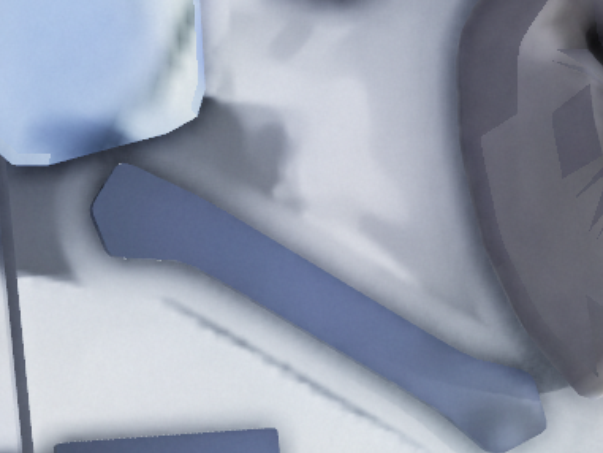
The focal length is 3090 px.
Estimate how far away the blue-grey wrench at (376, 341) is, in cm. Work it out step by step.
True span: about 20.4 cm
Edges: (96, 196), (545, 429)
Span in pixels = sqrt((545 - 96)^2 + (429 - 196)^2) = 506 px
Distance = focal length * true span / span in pixels = 3090 * 20.4 / 506 = 124.6 cm
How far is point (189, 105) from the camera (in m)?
1.202
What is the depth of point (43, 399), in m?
1.197
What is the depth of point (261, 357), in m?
1.218
